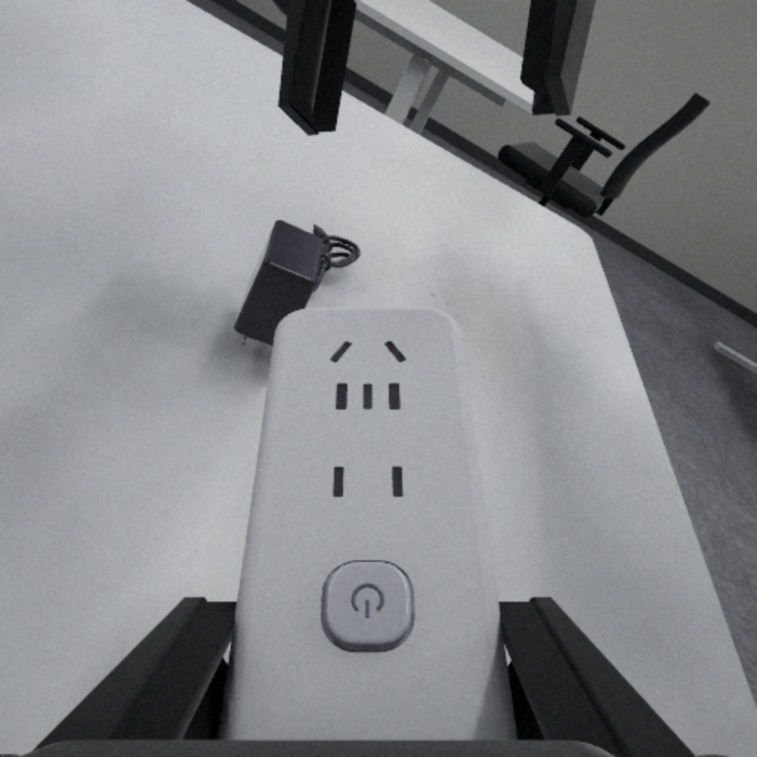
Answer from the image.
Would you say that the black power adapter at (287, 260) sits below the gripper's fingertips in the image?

No

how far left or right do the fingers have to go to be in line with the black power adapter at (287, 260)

Left by 0.04 meters

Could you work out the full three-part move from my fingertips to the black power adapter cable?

Left by 0.04 meters, up by 0.14 meters and forward by 0.35 meters

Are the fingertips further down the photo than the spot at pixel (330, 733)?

No

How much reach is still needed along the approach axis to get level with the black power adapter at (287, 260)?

Approx. 0.20 meters

